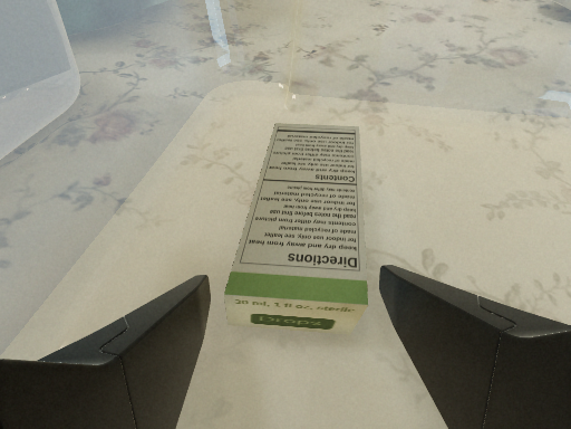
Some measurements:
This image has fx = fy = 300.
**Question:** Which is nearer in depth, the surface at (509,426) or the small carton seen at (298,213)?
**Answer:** the surface at (509,426)

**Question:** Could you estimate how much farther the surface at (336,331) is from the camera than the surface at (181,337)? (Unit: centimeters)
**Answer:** about 2.9 centimeters

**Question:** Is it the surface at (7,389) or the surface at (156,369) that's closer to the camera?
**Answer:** the surface at (7,389)

